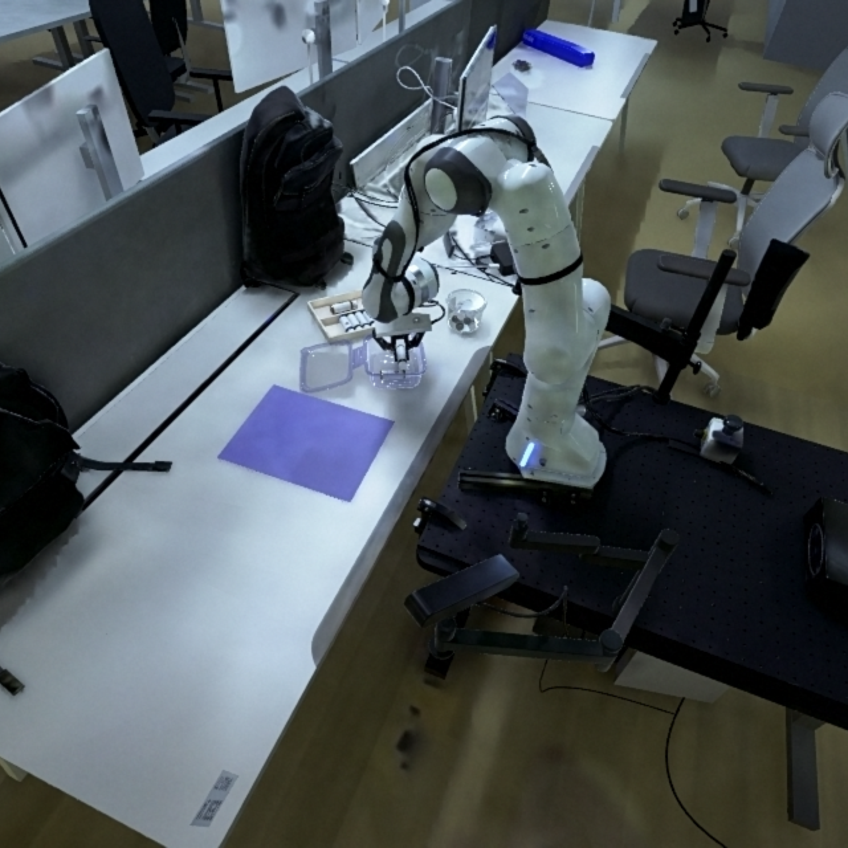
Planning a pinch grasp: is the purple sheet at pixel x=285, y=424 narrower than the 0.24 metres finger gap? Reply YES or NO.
NO
